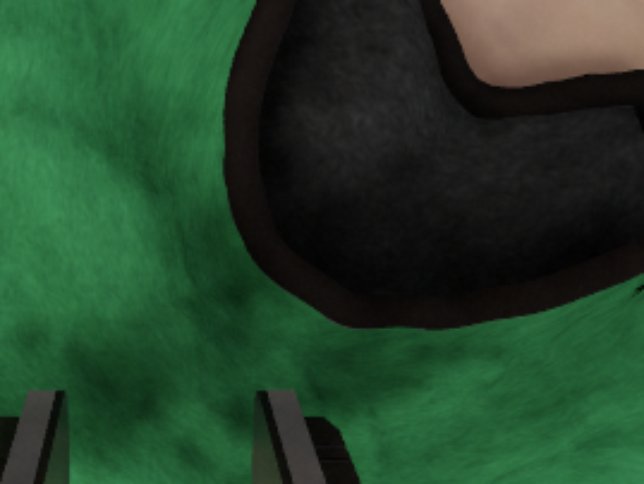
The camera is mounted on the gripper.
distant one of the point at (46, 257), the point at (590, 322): the point at (590, 322)
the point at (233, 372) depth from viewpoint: 19.3 centimeters
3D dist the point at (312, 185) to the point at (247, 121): 3.0 centimeters
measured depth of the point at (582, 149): 21.1 centimeters
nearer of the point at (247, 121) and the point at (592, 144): the point at (247, 121)
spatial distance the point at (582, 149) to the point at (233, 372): 8.4 centimeters
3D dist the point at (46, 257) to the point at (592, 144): 11.3 centimeters
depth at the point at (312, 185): 20.1 centimeters
